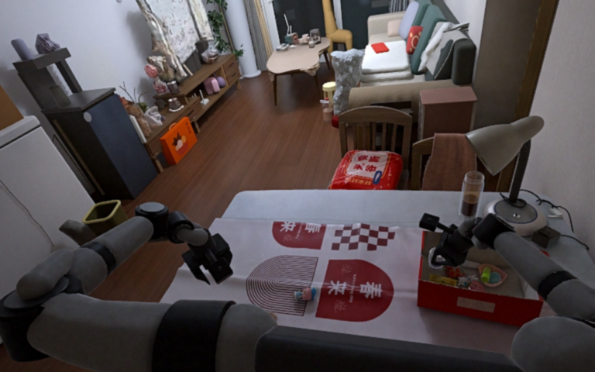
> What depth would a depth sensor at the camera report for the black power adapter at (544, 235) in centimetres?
95.2 cm
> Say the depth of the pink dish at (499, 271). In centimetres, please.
90.3 cm
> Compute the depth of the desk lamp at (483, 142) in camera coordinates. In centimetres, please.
83.7 cm
